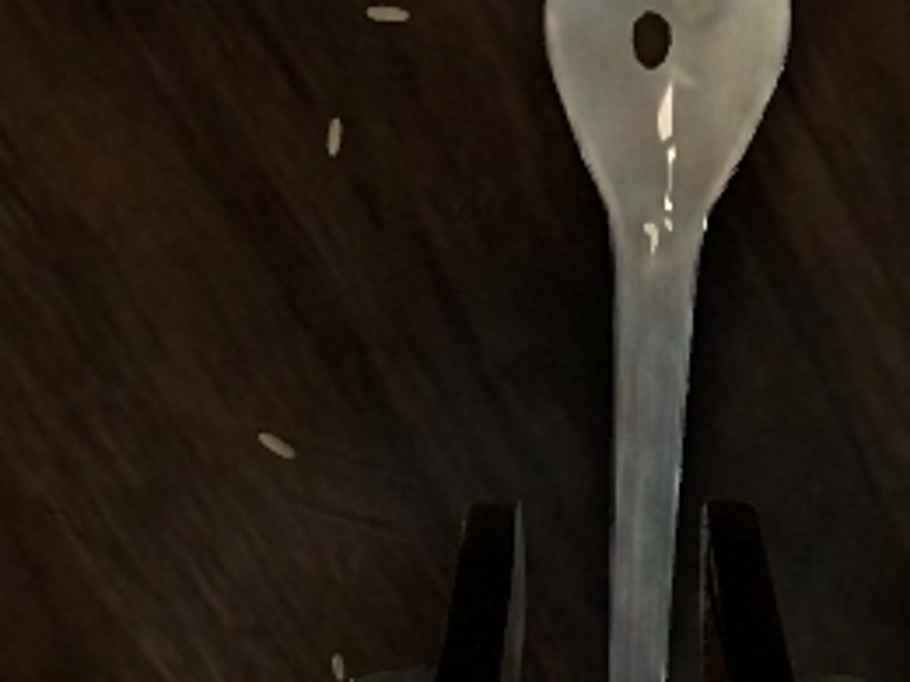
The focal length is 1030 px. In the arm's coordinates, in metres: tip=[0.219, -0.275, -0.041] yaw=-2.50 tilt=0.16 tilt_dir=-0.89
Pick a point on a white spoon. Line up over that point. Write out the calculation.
White spoon: pixel (684, 152)
Going straight down, the gripper lands at: (611, 409)
Error right in the image ≈ 0.012 m
Error up in the image ≈ 0.046 m
Image right, in the arm's axes = (cos(yaw), sin(yaw)) = (cos(-2.50), sin(-2.50)) = (-0.801, -0.598)
Image up, in the arm's axes = (-sin(yaw), cos(yaw)) = (0.598, -0.801)
Move = error right · image right + error up · image up = 0.012 · (-0.801, -0.598) + 0.046 · (0.598, -0.801) = (0.018, -0.044) m
New position = tip + move = (0.219, -0.275) + (0.018, -0.044) = (0.237, -0.319) m
Length of the move = √(0.018² + (-0.044)²) = 0.048 m
Lined up before the move (within 0.02 m)? 0.048 ≥ 0.02, so no
